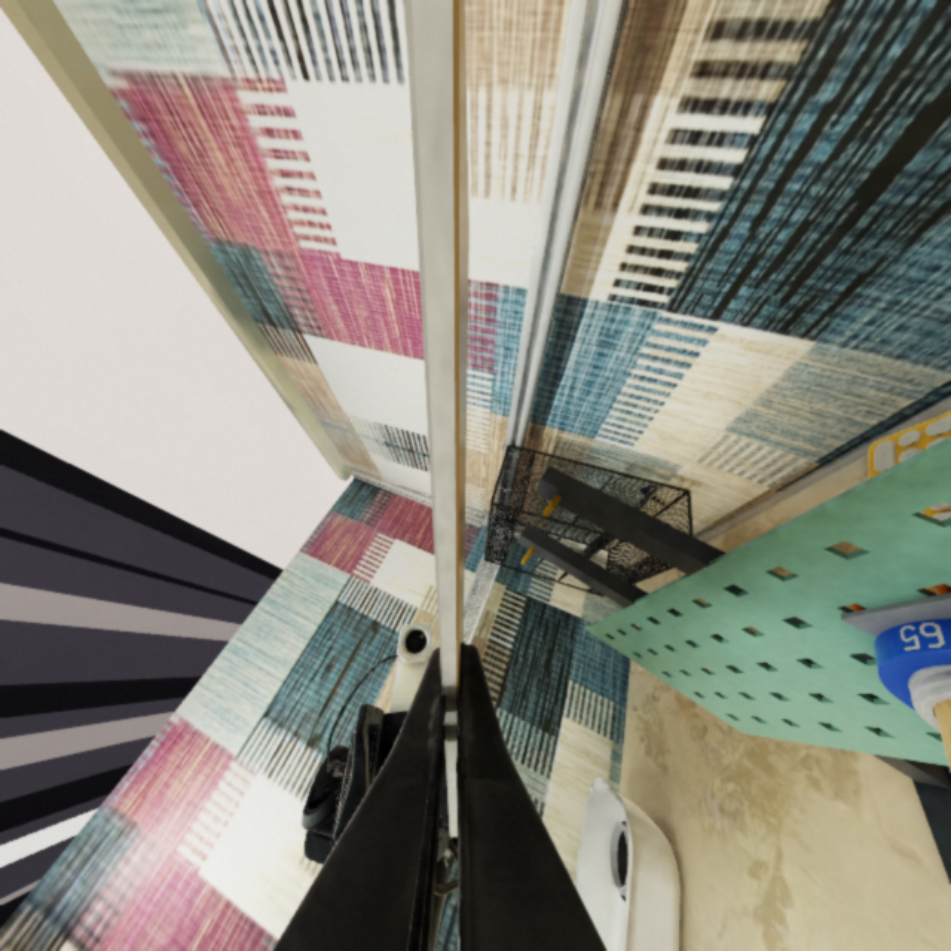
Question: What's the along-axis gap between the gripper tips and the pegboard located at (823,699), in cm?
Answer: 5.5

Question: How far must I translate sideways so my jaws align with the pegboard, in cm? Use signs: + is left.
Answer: -23.6

